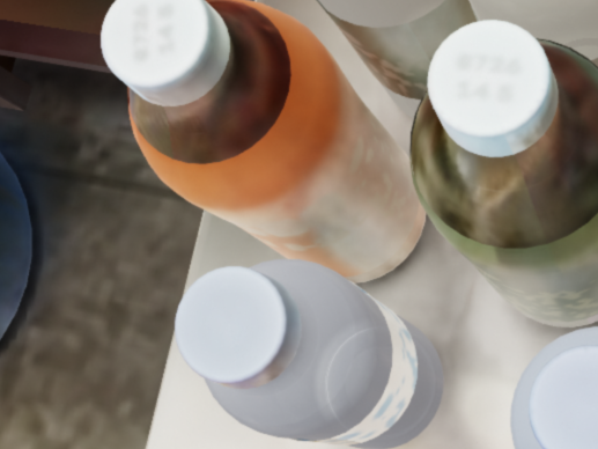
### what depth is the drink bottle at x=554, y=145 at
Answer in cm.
Roughly 32.6 cm.

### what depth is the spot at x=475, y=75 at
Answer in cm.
Roughly 30.5 cm.

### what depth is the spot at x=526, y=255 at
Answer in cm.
Roughly 35.4 cm.

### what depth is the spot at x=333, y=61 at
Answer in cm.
Roughly 39.4 cm.

